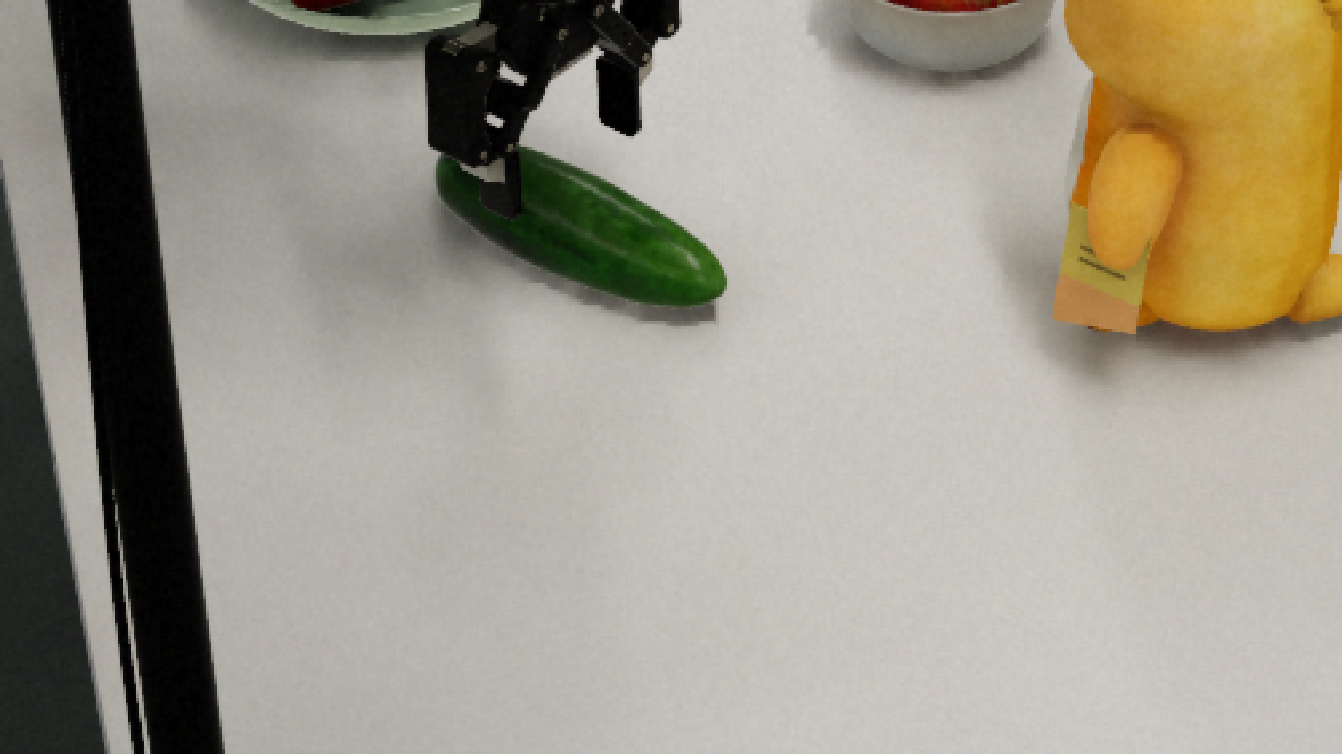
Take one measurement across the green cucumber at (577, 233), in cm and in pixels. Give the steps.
Real size ≈ 5.0 cm
Opposite edges: (559, 277), (601, 179)
Apparent size = √((601 - 559)² + (277 - 179)²) = 107 px
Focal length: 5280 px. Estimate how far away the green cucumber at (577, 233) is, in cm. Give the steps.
Distance from the camera = focal length × real size / apparent size = 5280 × 5.0 / 107 = 246.7 cm
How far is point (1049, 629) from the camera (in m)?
2.302
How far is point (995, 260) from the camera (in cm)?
251.0
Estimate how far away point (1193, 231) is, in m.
2.404
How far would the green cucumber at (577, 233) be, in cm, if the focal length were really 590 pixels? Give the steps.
Distance from the camera = focal length × real size / apparent size = 590 × 5.0 / 107 = 27.6 cm
